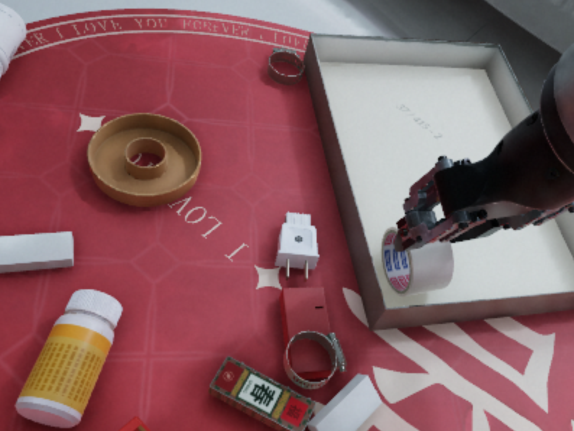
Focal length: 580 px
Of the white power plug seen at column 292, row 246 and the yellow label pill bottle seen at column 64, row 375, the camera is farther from the white power plug.
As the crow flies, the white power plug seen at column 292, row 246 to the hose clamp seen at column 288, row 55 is 0.224 metres.
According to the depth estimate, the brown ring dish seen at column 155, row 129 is 0.501 metres from the camera.
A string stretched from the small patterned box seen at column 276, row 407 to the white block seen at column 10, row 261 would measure 0.200 metres.
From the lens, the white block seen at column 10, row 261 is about 0.406 metres away.
